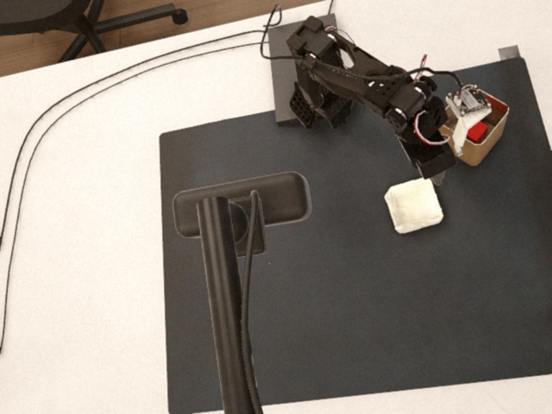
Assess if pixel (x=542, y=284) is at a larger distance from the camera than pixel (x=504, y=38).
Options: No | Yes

No

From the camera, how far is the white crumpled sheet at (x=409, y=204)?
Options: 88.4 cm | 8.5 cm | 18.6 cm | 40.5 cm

88.4 cm

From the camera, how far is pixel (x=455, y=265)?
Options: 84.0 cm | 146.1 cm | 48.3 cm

84.0 cm

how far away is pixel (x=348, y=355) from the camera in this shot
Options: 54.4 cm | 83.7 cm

83.7 cm

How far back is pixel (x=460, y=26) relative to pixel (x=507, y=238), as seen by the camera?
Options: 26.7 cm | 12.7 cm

12.7 cm

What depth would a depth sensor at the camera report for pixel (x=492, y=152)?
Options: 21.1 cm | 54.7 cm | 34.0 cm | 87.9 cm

87.9 cm

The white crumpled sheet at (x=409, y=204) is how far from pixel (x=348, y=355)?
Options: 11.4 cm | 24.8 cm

24.8 cm

